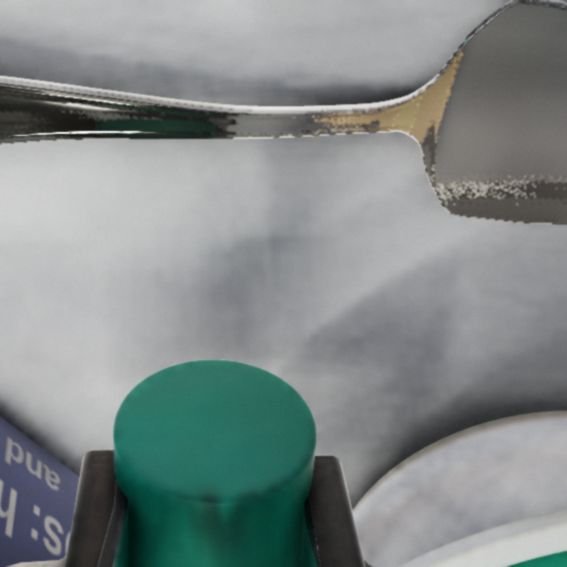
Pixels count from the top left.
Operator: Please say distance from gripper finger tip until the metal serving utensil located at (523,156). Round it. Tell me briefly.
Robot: About 4 in.
